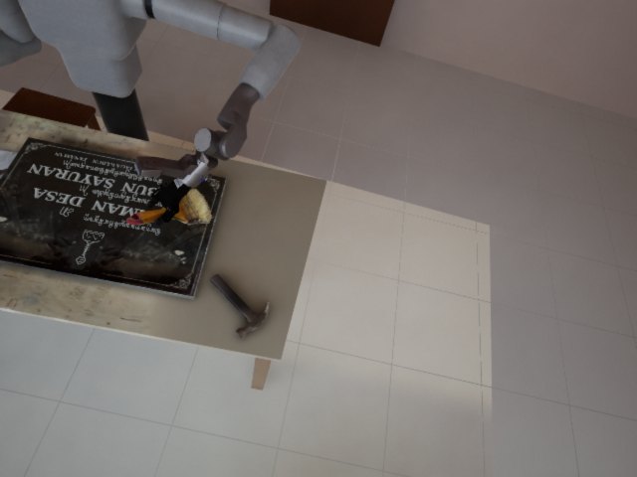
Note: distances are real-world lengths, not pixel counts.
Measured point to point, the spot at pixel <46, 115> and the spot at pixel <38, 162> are 0.59 m apart.
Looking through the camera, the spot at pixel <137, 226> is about 1.17 m away.
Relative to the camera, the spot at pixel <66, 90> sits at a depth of 2.34 m.
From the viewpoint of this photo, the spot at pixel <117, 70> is 1.17 m away.
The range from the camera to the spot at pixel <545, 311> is 2.15 m.
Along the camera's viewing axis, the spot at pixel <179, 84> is 2.51 m out.
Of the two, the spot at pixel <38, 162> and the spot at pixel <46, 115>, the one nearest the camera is the spot at pixel <38, 162>.
